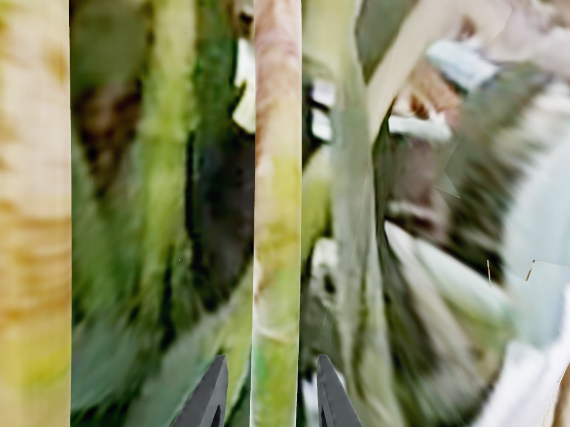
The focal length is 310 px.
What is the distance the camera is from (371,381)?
139mm

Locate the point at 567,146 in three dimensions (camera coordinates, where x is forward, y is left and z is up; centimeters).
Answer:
(13.0, -12.0, 2.8)

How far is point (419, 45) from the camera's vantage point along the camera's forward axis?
0.149 m

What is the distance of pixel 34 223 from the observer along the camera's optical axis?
0.226ft

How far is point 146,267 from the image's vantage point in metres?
0.123

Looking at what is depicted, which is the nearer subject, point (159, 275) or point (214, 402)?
point (214, 402)

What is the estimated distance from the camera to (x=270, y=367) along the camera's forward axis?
0.358ft

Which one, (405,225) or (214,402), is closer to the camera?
(214,402)

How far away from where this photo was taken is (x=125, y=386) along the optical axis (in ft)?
0.373

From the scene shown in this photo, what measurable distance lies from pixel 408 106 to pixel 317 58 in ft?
0.168

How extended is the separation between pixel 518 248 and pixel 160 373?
0.513ft

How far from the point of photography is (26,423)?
0.071m

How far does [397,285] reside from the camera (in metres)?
0.144

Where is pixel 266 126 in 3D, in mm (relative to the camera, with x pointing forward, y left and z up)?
(118, 7, 34)

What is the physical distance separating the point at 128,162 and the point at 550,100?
0.182 metres

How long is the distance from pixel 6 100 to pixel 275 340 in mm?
100

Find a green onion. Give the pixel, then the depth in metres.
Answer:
(265, 417), 0.108 metres

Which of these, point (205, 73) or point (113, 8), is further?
point (205, 73)
